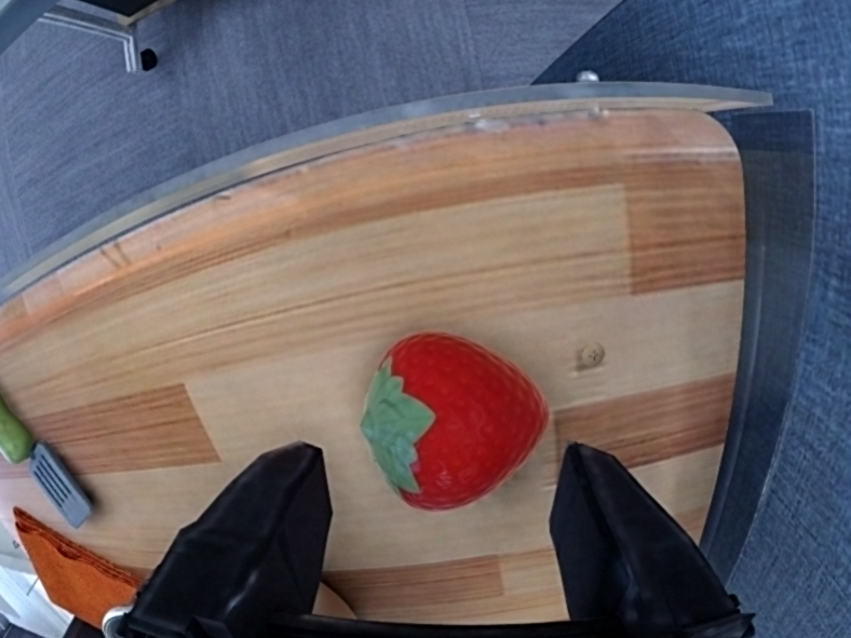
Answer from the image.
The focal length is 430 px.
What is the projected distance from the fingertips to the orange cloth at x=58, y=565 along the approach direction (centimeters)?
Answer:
2.5 cm.
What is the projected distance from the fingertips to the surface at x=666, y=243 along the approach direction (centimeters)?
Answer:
3.5 cm.
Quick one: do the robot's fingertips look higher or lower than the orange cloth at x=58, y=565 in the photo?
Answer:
Higher.
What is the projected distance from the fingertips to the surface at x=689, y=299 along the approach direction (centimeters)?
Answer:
3.5 cm.
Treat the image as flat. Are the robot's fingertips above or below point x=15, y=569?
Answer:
Above.
